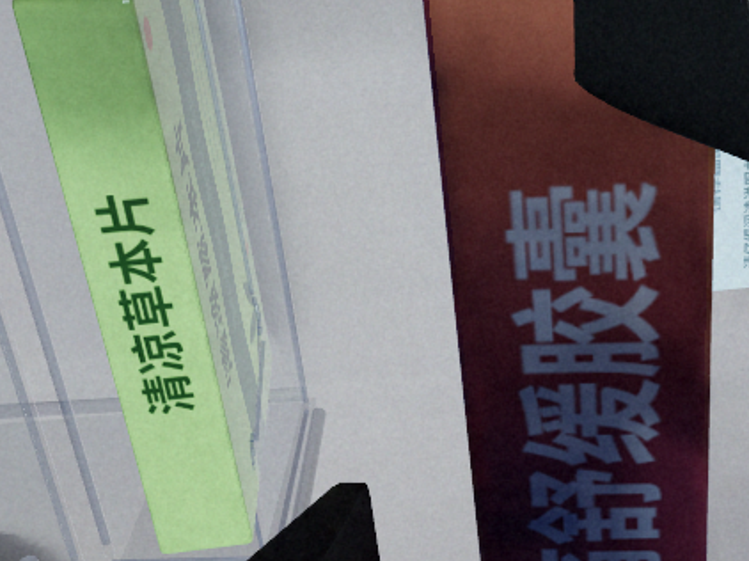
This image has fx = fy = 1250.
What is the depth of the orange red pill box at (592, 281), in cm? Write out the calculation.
Actual span: about 2.1 cm
Endpoints: (452, 296), (713, 269)
Apparent span = sqrt((713 - 452)^2 + (296 - 269)^2) = 262 px
Depth = focal length * actual span / apparent span = 1250 * 2.1 / 262 = 10.0 cm
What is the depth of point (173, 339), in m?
0.245
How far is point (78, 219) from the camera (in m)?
0.230
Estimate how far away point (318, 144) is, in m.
0.318
